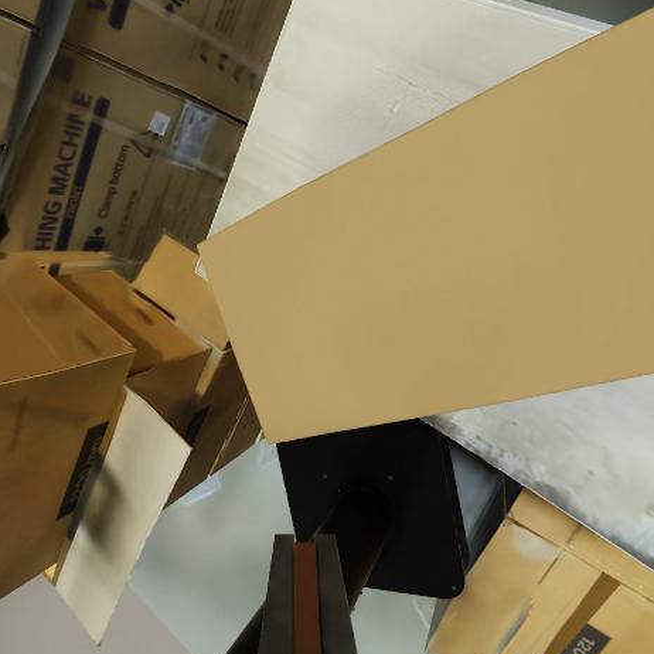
1. From the jaws, how far left or right is the brown cardboard box at [487, 268], in centimetres? Count right as positive.
18.9
2. How much more forward travel do the fingers need to be level with the brown cardboard box at [487, 268], in centimetres?
35.1
3. Teleop check — nudging the hand 94 cm forward, would it still be short of the point at [370, 224]? True or false?
false
